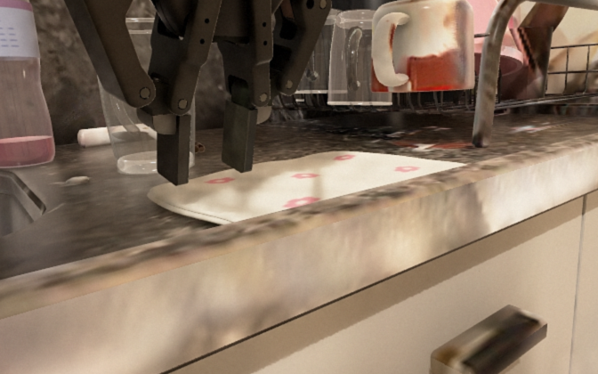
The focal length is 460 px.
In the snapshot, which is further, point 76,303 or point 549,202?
point 549,202

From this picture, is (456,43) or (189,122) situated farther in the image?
(456,43)

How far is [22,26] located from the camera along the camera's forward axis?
44.6 centimetres

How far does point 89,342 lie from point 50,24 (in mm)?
612

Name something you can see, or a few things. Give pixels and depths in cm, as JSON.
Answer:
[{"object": "pink bottle", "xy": [7, 82], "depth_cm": 44.4}, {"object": "grey dish rack", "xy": [482, 135], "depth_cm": 42.7}]

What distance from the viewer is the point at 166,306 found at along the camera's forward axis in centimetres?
14.3

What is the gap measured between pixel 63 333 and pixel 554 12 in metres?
0.670

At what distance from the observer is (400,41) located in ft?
1.314

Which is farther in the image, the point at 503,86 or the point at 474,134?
the point at 503,86

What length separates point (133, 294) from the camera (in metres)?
0.136

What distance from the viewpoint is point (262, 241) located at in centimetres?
16.2

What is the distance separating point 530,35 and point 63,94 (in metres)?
0.630

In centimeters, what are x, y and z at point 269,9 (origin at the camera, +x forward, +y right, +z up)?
(22.3, -1.5, 8.7)

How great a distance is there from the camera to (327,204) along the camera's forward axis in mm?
197

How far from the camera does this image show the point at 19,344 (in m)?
0.120

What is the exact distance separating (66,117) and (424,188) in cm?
58.0

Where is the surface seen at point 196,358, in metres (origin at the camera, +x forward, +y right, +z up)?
(0.153, -0.034, -0.056)

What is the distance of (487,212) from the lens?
0.248 meters
